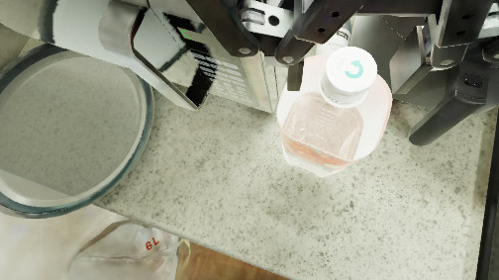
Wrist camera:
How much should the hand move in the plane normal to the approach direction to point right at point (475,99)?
right by 173 millimetres and up by 36 millimetres
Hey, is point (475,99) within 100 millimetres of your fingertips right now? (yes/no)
no
